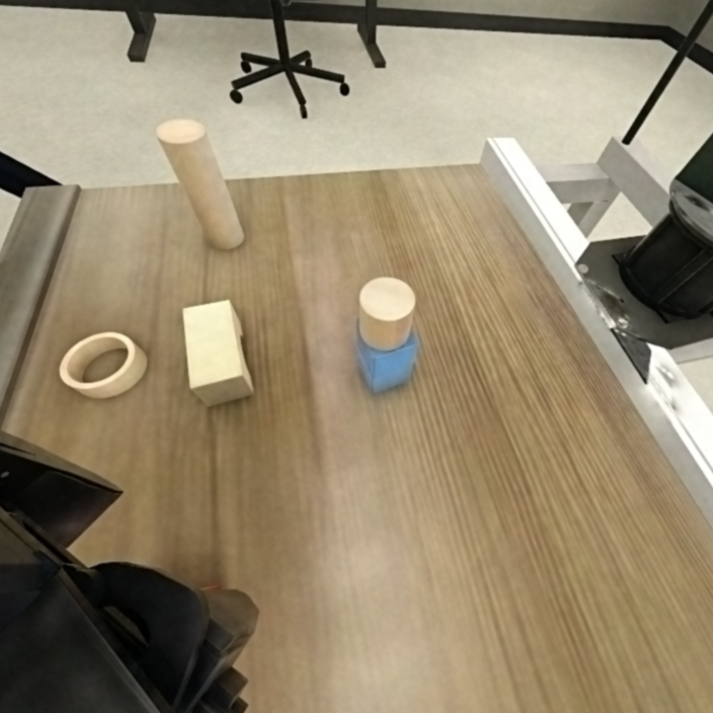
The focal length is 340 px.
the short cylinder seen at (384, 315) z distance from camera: 16.6 centimetres
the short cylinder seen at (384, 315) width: 2.7 centimetres
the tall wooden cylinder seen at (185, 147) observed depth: 21.6 centimetres
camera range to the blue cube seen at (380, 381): 22.2 centimetres
